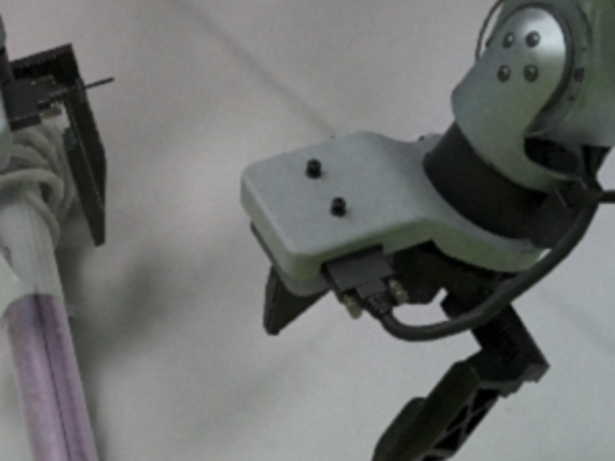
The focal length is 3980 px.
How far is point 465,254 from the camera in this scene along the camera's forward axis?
1.436 meters

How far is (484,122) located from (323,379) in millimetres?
351

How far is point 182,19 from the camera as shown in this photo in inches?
76.85

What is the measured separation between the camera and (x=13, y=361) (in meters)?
1.792

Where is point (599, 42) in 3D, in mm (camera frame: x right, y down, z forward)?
(102, -66, 1397)

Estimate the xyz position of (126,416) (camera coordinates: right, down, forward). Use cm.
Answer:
(-8.1, 8.3, 178.3)

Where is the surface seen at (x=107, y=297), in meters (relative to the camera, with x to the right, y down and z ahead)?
(-0.092, 0.031, 1.840)

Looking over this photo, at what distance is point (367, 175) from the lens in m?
1.425

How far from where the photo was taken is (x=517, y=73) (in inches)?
55.45

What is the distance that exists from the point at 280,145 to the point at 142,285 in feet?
0.311

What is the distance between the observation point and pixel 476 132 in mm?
1422

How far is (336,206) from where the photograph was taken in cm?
140.8

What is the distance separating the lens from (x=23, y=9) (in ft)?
6.582

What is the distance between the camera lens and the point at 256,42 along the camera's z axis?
1919mm
